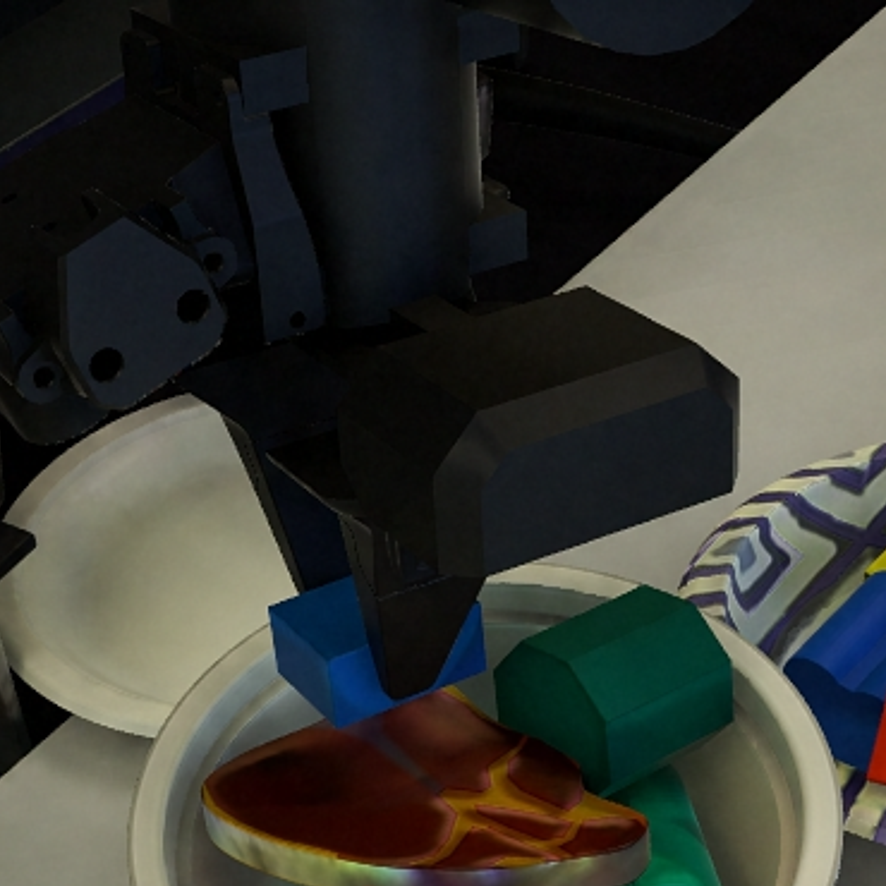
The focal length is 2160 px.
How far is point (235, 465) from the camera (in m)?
0.66
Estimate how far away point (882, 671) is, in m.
0.52
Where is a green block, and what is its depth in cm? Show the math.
Pixel: (654, 700)
Edge pixels: (529, 736), (717, 639)
Apparent size = √((717 - 529)² + (736 - 639)²) = 212 px
True size ≈ 4.8 cm
Distance from the camera = focal length × true size / apparent size = 2160 × 4.8 / 212 = 48.9 cm
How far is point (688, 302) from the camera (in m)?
0.70
